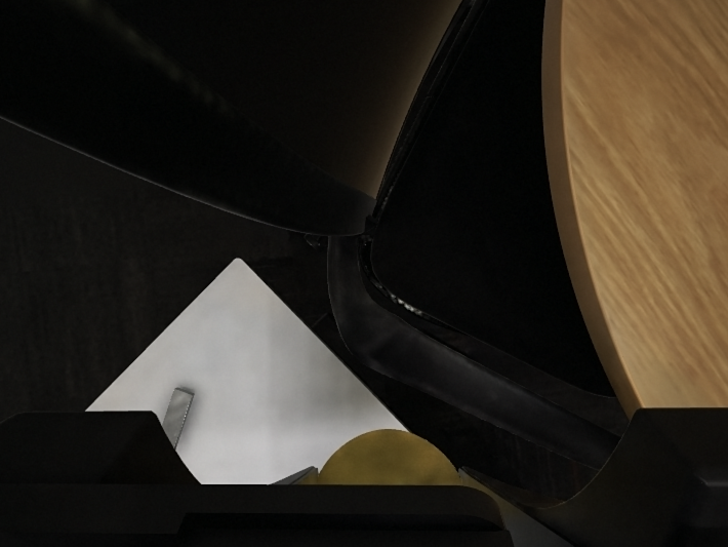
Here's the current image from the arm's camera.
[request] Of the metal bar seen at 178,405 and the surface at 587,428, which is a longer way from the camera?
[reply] The surface at 587,428
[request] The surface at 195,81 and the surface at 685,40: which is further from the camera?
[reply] The surface at 685,40
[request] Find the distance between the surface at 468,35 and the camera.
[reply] About 0.542m
